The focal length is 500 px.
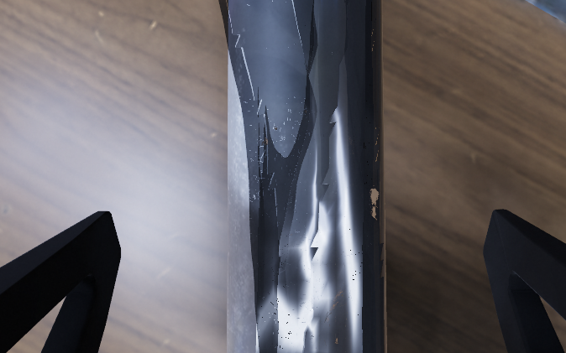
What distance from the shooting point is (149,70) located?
8.24 inches

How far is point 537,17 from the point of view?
204 millimetres

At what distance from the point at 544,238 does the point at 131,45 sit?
175 millimetres

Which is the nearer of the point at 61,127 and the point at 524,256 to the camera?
the point at 524,256

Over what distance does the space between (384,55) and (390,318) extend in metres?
0.109

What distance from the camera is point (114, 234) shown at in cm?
12.1

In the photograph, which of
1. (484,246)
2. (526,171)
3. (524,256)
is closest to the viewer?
(524,256)

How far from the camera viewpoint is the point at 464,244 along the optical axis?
0.207 m

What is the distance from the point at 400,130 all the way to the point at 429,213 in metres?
0.037

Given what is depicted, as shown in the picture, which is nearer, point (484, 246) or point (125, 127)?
point (484, 246)

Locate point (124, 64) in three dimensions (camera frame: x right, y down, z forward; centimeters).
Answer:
(-6.6, -4.7, 21.0)

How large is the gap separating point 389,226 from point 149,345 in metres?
0.110

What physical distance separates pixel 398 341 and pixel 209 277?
0.082 m

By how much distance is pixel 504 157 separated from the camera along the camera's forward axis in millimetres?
206

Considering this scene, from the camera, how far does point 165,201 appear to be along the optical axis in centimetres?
21.0

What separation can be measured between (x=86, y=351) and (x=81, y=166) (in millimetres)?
118

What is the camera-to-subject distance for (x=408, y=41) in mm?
206

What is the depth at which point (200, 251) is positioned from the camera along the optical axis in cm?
21.0

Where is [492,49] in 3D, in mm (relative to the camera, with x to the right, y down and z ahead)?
(89, -54, 205)

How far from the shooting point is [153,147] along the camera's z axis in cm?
21.0

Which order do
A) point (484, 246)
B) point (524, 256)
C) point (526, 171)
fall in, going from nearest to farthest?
point (524, 256) → point (484, 246) → point (526, 171)

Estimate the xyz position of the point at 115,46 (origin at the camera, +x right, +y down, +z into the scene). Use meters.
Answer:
(-0.070, -0.055, 0.210)

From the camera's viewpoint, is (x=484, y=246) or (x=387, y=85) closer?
(x=484, y=246)
